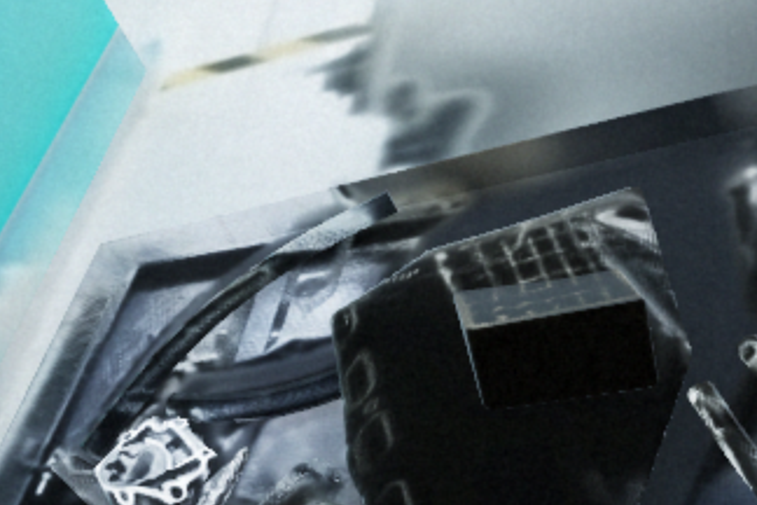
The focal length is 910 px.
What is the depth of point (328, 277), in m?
0.82
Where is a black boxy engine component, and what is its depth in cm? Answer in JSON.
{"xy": [519, 403], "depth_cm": 56.2}
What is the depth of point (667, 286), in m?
0.58
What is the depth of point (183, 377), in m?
0.81
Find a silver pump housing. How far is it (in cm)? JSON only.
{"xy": [157, 466], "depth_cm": 70.9}
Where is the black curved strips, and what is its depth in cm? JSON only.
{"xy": [223, 300], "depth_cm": 82.4}
